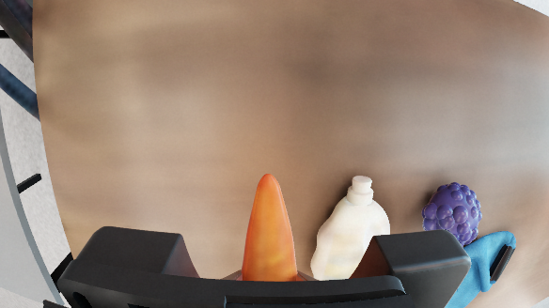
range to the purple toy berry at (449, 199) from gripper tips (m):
0.142
